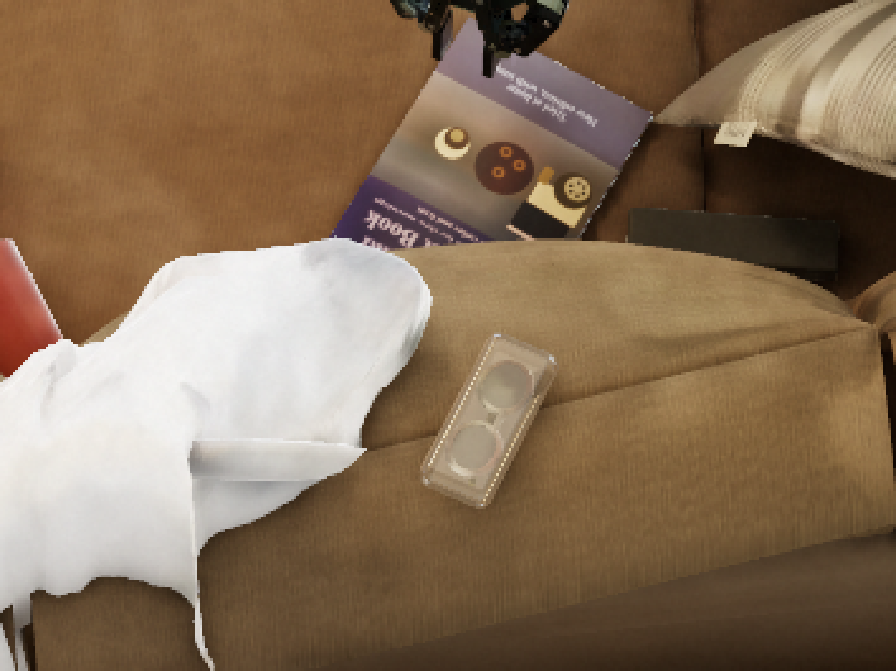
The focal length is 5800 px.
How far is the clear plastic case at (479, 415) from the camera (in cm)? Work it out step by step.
Actual size ≈ 4.8 cm
Endpoints: (454, 402), (523, 438)
Size in pixels = √((523 − 454)² + (438 − 402)²) = 78 px
Distance = focal length × actual size / size in pixels = 5800 × 4.8 / 78 = 356.9 cm
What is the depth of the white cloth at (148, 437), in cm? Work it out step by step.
Actual size ≈ 17.5 cm
Endpoints: (30, 354), (261, 516)
Size in pixels = √((261 − 30)² + (516 − 354)²) = 282 px
Distance = focal length × actual size / size in pixels = 5800 × 17.5 / 282 = 359.9 cm
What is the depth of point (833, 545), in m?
3.661
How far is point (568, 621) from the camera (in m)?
3.667
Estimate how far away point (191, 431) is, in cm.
351.3
